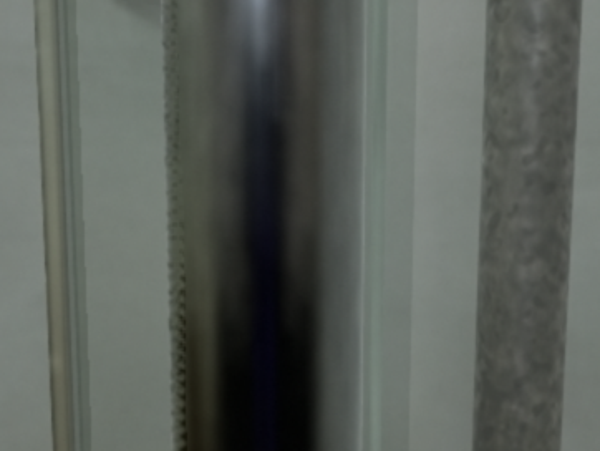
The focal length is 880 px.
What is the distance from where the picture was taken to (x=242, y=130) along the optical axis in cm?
7.3

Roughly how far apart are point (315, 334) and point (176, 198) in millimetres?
17

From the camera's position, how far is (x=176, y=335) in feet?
0.261

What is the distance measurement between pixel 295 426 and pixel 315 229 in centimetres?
1.7

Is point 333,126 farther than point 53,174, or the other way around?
point 53,174

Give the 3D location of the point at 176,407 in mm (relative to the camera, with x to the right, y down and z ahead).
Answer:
(-11, 17, 81)

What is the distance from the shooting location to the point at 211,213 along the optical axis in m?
0.075

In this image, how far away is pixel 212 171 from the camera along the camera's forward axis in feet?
0.244

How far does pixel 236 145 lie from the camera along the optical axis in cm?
7.4

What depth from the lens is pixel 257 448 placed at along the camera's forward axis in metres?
0.076

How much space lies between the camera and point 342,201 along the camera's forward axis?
0.252ft

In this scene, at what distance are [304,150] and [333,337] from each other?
0.66 inches

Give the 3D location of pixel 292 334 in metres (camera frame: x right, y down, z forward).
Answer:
(-0.001, 0.009, 0.075)

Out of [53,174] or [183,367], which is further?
[53,174]

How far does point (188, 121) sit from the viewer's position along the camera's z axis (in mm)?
76

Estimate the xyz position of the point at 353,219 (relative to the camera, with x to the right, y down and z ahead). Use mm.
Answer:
(5, 0, 79)

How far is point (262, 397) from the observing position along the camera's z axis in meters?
0.075

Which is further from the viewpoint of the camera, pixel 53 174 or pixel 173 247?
pixel 53 174
